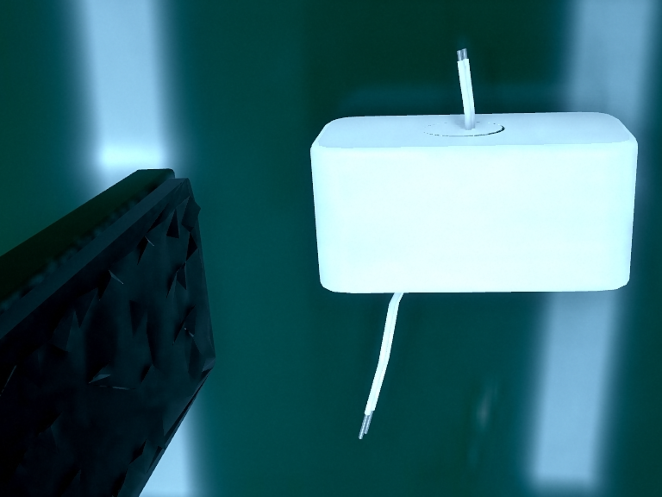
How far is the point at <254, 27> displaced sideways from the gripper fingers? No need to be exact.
3 centimeters to the left
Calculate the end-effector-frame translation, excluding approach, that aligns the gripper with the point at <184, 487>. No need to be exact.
5 centimeters to the left, 5 centimeters down
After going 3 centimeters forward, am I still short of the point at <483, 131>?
no
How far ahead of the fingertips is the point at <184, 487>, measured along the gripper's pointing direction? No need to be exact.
around 3 centimeters
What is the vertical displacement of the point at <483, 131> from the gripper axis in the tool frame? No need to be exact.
1 centimeter up
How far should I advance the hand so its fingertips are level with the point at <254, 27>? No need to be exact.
around 3 centimeters
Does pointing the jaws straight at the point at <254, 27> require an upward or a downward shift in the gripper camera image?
up
